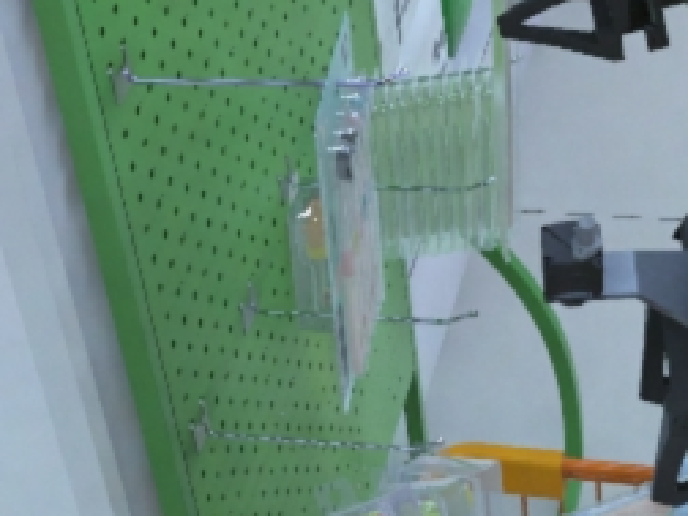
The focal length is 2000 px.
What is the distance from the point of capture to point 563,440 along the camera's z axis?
222.4cm

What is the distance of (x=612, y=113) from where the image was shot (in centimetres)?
269.2

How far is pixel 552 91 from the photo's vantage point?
2.746m

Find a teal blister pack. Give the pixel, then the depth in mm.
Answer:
(361, 252), 1277 mm

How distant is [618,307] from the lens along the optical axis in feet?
7.832

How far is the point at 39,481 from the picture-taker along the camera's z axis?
1.322m

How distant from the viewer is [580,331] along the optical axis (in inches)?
92.96

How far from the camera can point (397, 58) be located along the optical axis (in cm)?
215.8

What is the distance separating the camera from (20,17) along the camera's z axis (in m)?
1.151

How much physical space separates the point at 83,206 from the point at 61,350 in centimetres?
9.2

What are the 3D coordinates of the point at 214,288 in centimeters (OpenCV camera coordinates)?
(-9.2, 2.2, 143.9)

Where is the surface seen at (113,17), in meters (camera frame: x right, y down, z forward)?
(-0.138, -0.144, 1.221)
